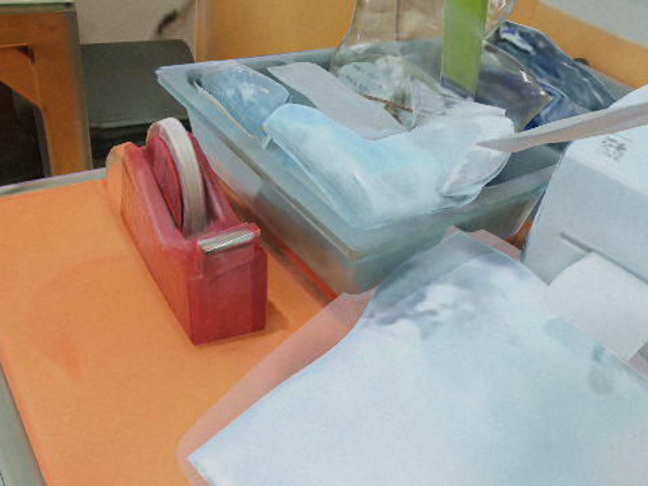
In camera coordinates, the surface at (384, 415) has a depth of 35.6 cm.
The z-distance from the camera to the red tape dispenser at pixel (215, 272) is 39.0 cm.
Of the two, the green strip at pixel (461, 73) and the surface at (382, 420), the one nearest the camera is the surface at (382, 420).
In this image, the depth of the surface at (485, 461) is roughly 33.6 cm.
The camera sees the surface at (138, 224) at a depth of 46.0 cm.
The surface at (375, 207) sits 39.2 cm from the camera.
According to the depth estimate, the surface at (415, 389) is 36.7 cm from the camera.
